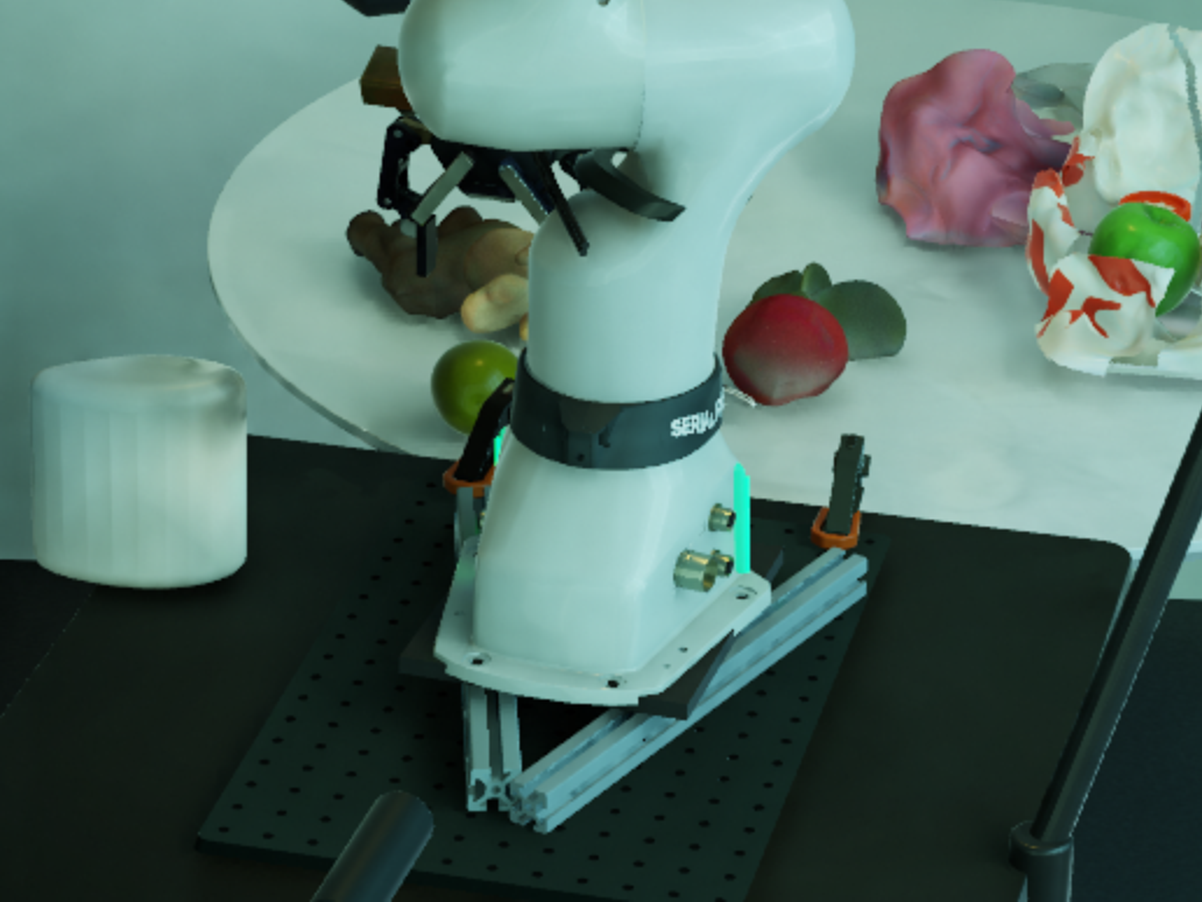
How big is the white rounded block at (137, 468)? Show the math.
Real span ≈ 14.0 cm
Edge pixels: (137, 354), (137, 587)
Span in pixels = 587 − 354 = 233 px
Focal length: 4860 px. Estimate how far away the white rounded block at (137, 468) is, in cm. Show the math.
Depth = focal length × real span / span in pixels = 4860 × 14.0 / 233 = 292.0 cm
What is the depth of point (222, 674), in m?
2.851
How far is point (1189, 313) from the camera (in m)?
3.420
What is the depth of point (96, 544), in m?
2.923
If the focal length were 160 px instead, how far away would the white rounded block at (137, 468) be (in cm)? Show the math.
Depth = focal length × real span / span in pixels = 160 × 14.0 / 233 = 9.6 cm
